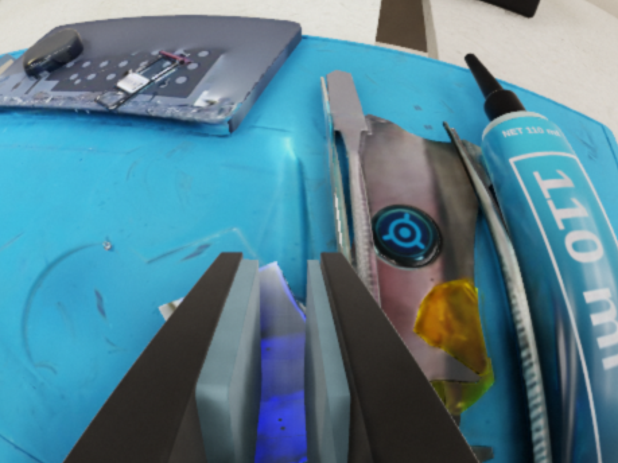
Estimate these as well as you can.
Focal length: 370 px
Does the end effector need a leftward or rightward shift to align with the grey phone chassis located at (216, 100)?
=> Left for the grey phone chassis located at (216, 100).
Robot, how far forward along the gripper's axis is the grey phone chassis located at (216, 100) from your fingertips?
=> 2.4 inches more.
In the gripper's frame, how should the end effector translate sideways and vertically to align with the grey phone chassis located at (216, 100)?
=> The gripper should go 0.9 inches to the left and 2.0 inches up.
